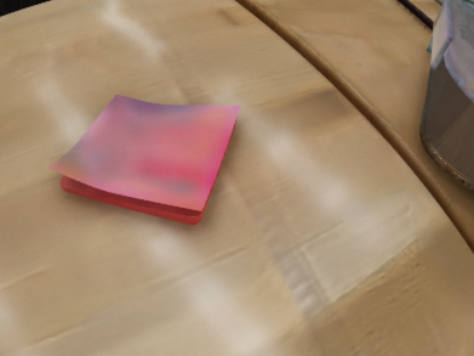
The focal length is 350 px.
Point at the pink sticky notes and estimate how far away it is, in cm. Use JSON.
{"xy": [154, 180], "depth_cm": 14.5}
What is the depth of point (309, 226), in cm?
14.7
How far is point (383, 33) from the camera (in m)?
0.253
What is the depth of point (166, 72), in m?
0.195
